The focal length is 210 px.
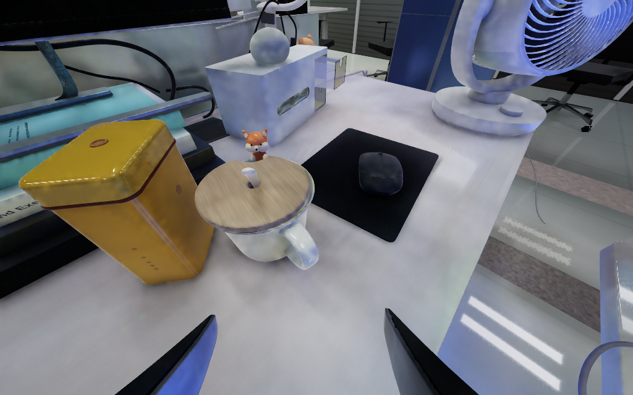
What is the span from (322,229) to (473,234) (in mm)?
177

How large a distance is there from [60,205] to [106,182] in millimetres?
37

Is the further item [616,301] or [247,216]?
[616,301]

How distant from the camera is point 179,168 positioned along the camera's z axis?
19.4 cm

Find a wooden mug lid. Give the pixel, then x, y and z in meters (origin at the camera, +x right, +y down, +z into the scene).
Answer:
[261,205], at (-0.046, 0.006, 0.177)

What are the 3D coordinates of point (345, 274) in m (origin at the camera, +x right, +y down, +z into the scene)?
(0.030, 0.079, 0.217)

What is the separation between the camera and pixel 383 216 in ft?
0.88

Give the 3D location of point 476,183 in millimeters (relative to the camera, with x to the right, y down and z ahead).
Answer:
(238, -21, 316)

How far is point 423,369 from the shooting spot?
0.215 feet

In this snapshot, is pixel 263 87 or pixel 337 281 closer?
pixel 337 281

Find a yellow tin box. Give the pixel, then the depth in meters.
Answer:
[179,247], 0.185 meters

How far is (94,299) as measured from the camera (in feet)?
0.66

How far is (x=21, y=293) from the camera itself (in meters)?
0.20

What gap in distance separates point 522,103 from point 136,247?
67.2 centimetres

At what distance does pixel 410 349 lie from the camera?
0.238ft

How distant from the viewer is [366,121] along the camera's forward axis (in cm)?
46.3

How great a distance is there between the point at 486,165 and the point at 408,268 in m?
0.26

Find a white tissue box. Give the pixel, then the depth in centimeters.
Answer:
(290,105), 40.5 centimeters

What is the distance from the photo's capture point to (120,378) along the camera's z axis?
160 millimetres

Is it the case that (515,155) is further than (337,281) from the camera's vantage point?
Yes

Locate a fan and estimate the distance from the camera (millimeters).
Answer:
(580, 29), 302 millimeters
